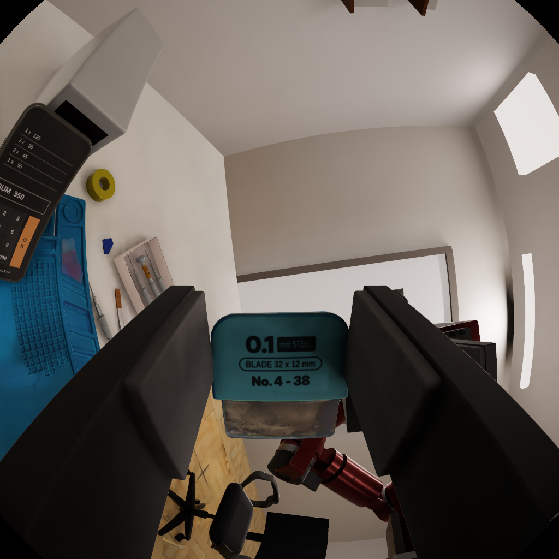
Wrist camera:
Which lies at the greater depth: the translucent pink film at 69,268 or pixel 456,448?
The translucent pink film at 69,268
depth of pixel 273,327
6.7 cm
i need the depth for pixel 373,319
4.8 cm
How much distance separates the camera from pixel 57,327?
20.7 cm
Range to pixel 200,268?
58.5 cm
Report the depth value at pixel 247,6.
65.6 cm
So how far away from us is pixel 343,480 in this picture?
38.7 cm
